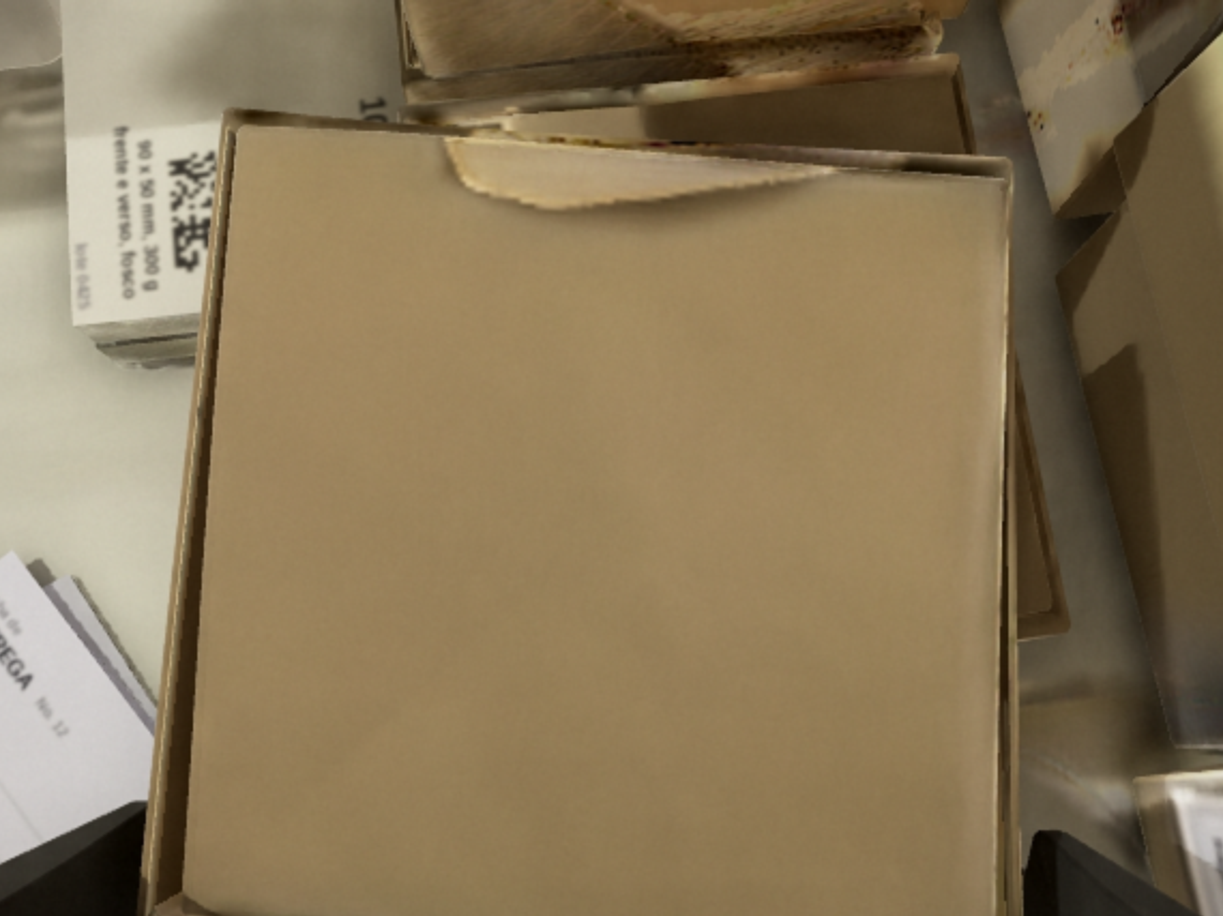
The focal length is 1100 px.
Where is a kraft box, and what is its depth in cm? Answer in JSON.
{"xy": [528, 432], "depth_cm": 10.3}
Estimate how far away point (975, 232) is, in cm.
10.8
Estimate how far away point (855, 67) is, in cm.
14.6
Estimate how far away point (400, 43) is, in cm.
14.7
